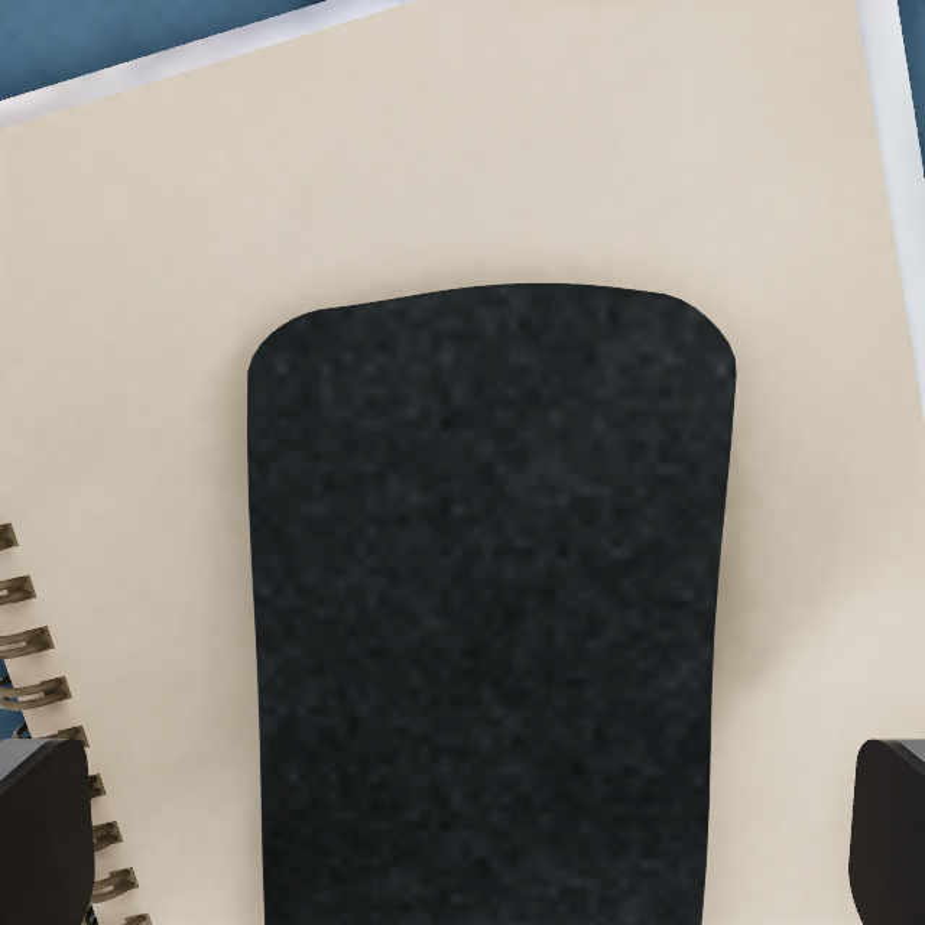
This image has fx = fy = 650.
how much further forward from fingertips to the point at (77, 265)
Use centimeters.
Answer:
~2.4 centimetres.
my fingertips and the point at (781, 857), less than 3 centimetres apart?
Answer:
Nope.
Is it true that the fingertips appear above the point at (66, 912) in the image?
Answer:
Yep.
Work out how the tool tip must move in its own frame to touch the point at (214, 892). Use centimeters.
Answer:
Left by 4.2 centimetres, down by 3.5 centimetres and forward by 2.4 centimetres.
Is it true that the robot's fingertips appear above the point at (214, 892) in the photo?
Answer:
Yep.
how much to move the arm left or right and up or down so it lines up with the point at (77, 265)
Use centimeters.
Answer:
Left by 5.7 centimetres and up by 6.5 centimetres.
